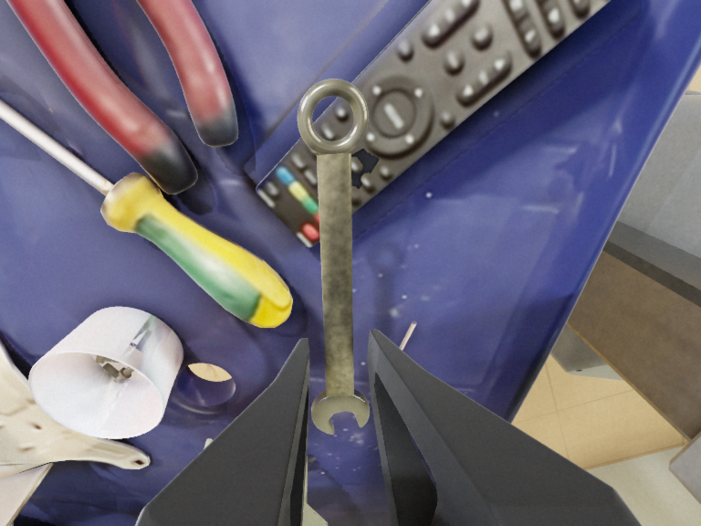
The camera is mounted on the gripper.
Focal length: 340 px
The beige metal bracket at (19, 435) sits 20.2 centimetres from the camera.
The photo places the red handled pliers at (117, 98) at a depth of 12.3 centimetres.
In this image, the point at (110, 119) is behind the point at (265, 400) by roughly 5.2 centimetres.
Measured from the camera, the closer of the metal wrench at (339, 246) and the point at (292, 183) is the metal wrench at (339, 246).
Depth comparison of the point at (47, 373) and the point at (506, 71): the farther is the point at (47, 373).
